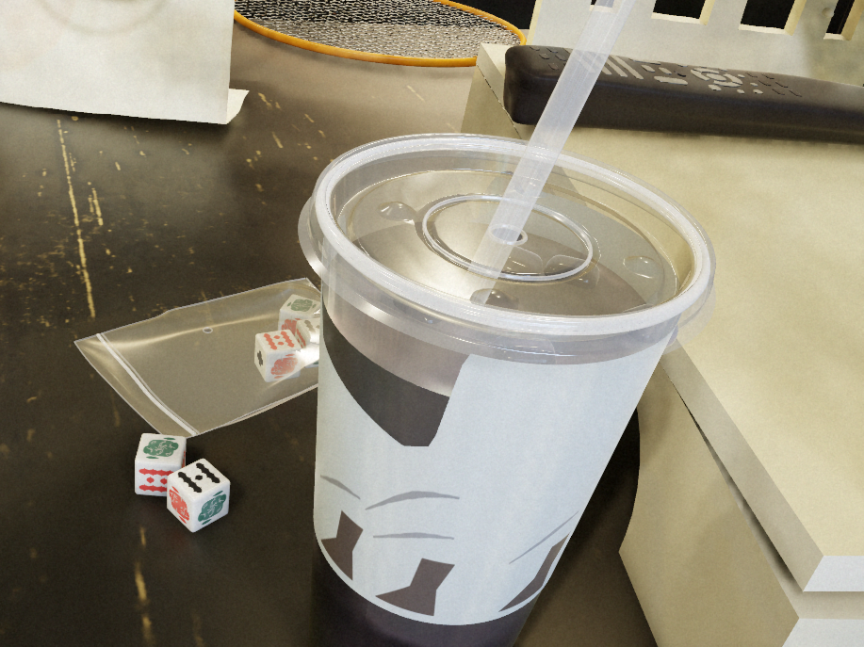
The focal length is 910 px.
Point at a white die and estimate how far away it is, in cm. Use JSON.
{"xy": [203, 503], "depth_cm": 30.7}
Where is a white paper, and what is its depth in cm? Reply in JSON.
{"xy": [24, 27], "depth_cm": 59.7}
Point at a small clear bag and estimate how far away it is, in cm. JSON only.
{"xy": [169, 357], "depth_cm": 37.4}
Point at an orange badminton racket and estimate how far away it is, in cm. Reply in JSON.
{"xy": [418, 62], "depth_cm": 78.0}
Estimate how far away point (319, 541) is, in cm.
23.6
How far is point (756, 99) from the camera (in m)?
0.451
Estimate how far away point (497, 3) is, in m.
1.332
